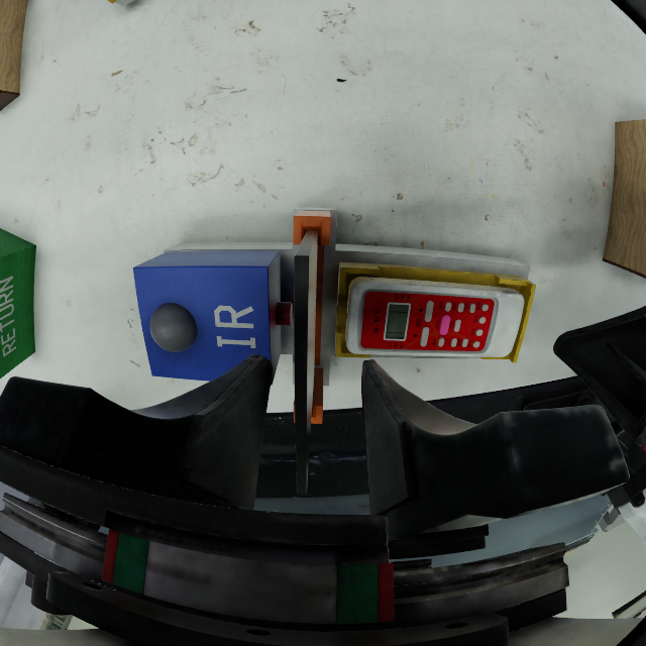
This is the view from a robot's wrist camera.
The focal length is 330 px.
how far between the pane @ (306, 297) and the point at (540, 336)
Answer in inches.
approx 11.2 in
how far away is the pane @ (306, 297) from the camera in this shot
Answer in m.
Roughly 0.113 m.
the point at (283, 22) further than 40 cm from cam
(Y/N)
N.
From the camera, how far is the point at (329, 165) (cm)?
Approximately 23.0 cm.
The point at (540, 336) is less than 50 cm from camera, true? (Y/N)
Y.
